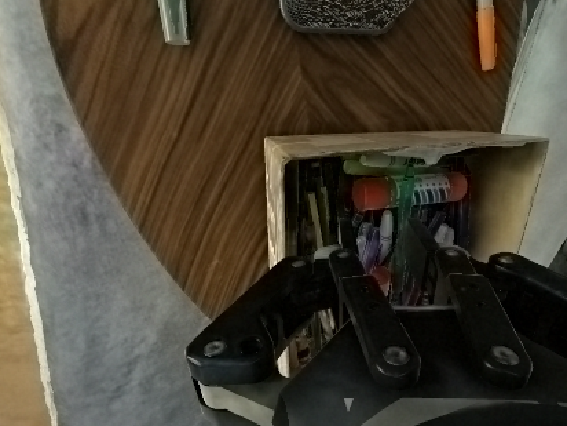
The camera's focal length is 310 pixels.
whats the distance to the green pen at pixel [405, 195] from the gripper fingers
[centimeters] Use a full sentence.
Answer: The gap from the gripper tips to the green pen at pixel [405, 195] is around 8.8 centimeters.
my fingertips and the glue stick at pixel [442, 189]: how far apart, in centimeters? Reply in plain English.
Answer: Straight-line range from the fingertips to the glue stick at pixel [442, 189]: 13.2 centimeters.
